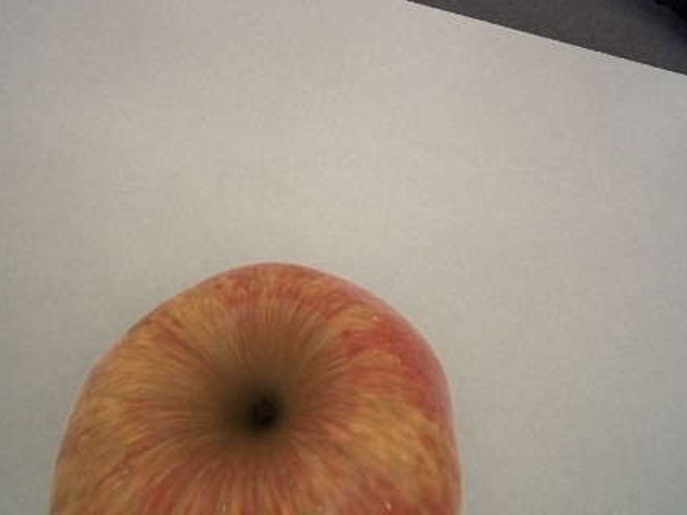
Looking at this photo, what's the depth of pixel [448, 259]? Reply in plain English.
Depth: 0.165 metres.
Could you estimate how far pixel [404, 258] is from the camera? Reply in plain English.
I'd say 0.160 metres.
How far off is pixel [634, 285] from whoever took this picture? Reply in plain English.
The depth is 0.176 metres.
Depth of pixel [245, 288] from the viewer? Reply in plain English.
I'd say 0.063 metres.
Estimate how far from the lens pixel [610, 161] is. Reply in plain English.
Around 0.244 metres.
Give me the range from the camera to pixel [261, 79]. Reply in plain English.
That's 0.234 metres.
